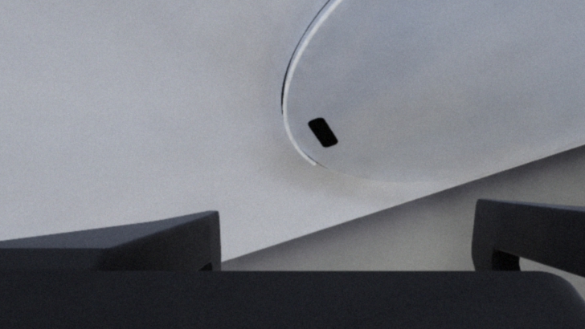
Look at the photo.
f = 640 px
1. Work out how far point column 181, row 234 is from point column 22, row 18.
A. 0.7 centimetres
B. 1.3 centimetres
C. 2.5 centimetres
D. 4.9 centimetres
D. 4.9 centimetres
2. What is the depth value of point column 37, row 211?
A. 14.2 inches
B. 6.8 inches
B. 6.8 inches
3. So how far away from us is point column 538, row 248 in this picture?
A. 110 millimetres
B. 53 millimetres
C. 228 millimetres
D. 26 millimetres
A. 110 millimetres
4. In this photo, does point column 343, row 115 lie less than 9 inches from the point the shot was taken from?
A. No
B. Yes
B. Yes
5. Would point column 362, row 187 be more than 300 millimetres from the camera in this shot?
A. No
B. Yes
A. No
